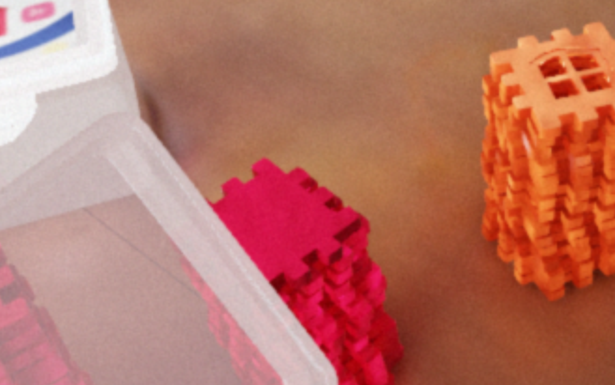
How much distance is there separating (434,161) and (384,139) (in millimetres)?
31

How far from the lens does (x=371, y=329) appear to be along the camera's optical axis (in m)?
0.34

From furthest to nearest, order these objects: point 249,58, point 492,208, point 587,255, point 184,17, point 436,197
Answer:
point 184,17 > point 249,58 > point 436,197 > point 492,208 > point 587,255

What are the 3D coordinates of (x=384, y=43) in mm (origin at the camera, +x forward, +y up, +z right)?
(517, 84, 44)

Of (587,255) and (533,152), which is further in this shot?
(587,255)

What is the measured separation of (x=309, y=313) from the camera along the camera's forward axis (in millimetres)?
313

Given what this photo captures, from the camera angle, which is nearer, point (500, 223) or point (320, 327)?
point (320, 327)

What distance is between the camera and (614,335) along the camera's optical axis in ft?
1.21

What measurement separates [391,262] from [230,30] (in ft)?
0.67

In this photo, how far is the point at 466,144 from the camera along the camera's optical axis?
0.45 meters

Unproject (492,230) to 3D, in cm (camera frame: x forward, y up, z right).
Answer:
(40.6, -1.7, 8.3)

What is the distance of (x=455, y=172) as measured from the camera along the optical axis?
0.44 metres

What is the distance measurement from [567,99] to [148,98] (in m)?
0.25

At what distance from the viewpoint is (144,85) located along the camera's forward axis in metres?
0.52

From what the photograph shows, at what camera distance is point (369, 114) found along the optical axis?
0.48m

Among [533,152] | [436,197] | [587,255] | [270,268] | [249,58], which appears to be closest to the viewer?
[270,268]

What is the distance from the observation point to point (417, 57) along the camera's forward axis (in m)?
0.51

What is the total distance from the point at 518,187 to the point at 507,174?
0.044 feet

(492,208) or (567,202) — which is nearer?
(567,202)

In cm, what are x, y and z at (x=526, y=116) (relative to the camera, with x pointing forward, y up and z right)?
(34.3, 2.9, 8.3)

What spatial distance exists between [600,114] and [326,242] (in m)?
0.12

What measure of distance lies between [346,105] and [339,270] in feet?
0.62

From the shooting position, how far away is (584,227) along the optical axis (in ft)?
1.19
